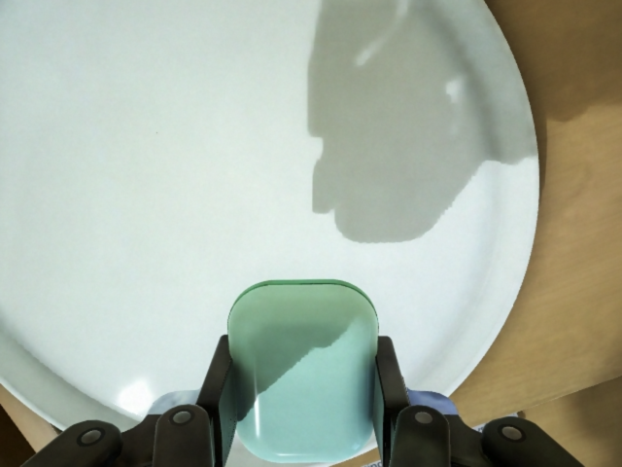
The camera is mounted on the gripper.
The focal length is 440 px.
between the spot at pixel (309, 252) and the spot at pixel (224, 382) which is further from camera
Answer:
The spot at pixel (309, 252).
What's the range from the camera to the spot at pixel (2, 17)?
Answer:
~17.4 cm.
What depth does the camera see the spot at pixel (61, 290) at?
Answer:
~20.6 cm.
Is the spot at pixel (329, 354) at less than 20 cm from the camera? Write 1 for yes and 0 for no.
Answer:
1
